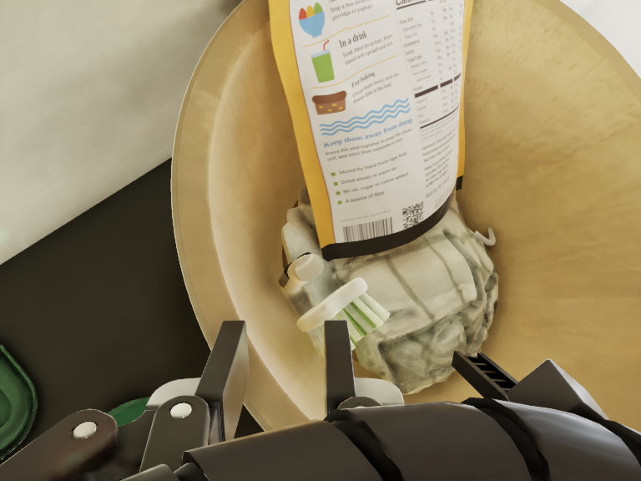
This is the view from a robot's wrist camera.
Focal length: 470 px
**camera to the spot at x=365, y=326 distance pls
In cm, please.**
23.8 centimetres

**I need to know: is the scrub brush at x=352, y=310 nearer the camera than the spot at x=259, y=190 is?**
yes

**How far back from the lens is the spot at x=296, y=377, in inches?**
9.6 inches

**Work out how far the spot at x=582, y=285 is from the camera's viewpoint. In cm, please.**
32.8 centimetres

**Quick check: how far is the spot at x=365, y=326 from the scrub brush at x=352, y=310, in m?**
0.010 metres

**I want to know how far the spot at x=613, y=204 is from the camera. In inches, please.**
12.6 inches

